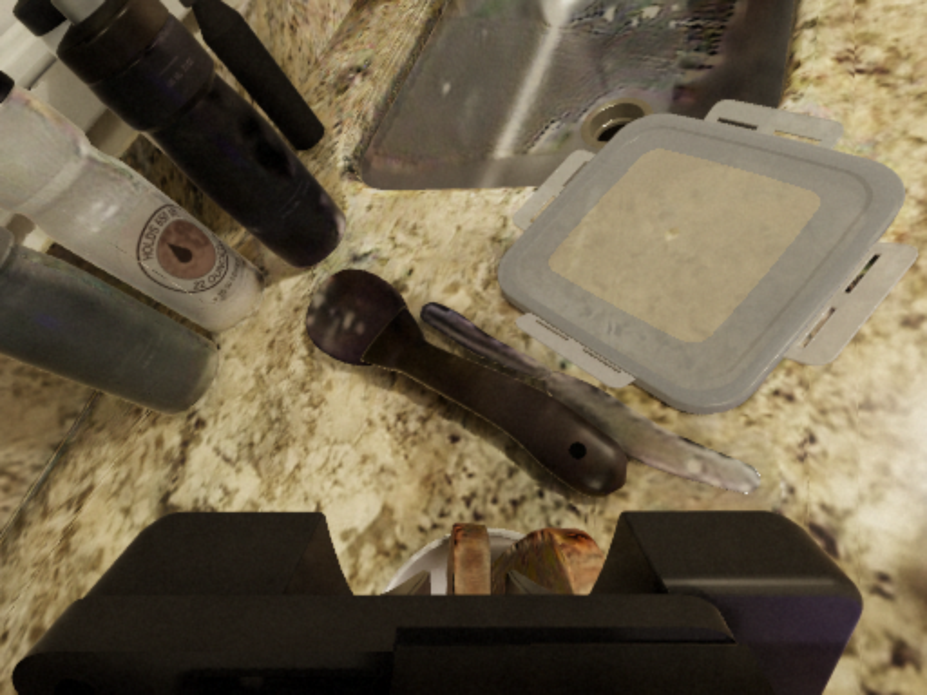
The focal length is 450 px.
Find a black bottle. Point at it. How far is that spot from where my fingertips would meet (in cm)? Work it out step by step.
Where the fingertips would meet: at (467, 581), depth ≈ 15.0 cm
Black bottle: at (169, 85), depth ≈ 26.8 cm
Forward = object depth - fingertip depth = 26.8 - 15.0 = 11.8 cm
Right of the fingertips ≈ -17.7 cm
Down from the fingertips ≈ -23.5 cm
Distance = √(forward² + right² + down²) = √(11.8² + (-17.7)² + (-23.5)²) = 31.7 cm
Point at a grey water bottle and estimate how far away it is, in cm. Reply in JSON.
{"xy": [178, 370], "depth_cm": 35.2}
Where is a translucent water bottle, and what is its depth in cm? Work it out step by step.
Pixel: (178, 256)
Opposite edges: (85, 260), (147, 181)
Span in pixels = √((147 - 85)² + (260 - 181)²) = 100 px
Actual span ≈ 7.1 cm
Depth = focal length · actual span / span in pixels = 450 · 7.1 / 100 = 31.9 cm
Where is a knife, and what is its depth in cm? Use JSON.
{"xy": [692, 456], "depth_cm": 21.8}
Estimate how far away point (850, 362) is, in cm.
21.3
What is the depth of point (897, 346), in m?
0.208
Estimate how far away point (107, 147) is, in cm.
43.9
